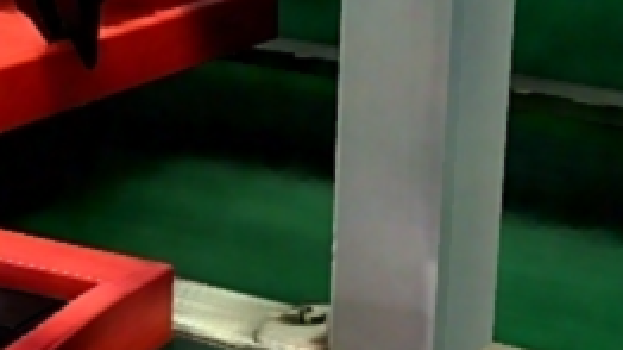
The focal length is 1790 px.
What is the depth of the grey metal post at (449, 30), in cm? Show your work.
Physical size ~ 6.1 cm
Edge pixels: (340, 26), (513, 33)
Size in the image = sqrt((513 - 340)**2 + (33 - 26)**2) = 173 px
Distance from the camera = focal length * physical size / size in the image = 1790 * 6.1 / 173 = 63.1 cm
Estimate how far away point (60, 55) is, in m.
0.789
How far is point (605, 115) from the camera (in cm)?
99.4
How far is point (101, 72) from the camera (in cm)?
81.7
